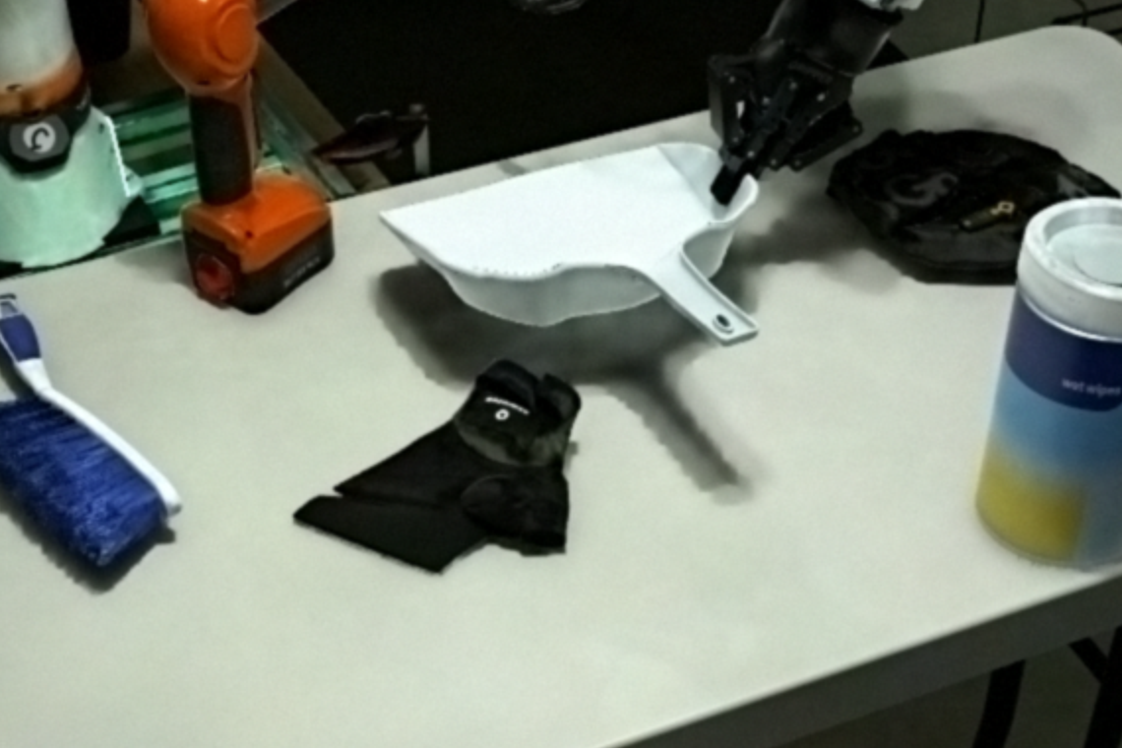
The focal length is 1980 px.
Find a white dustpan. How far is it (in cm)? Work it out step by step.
Location: (605, 215)
Opposite edges: (403, 245), (728, 245)
Span in the image = 728 - 403 = 325 px
Physical span ~ 22.9 cm
Depth = focal length * physical span / span in the image = 1980 * 22.9 / 325 = 139.5 cm
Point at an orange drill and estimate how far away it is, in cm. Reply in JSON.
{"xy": [237, 233], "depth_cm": 141.2}
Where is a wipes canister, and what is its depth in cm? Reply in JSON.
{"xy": [1085, 443], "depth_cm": 119.6}
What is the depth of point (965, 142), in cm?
158.1
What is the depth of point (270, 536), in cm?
129.3
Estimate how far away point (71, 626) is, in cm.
123.6
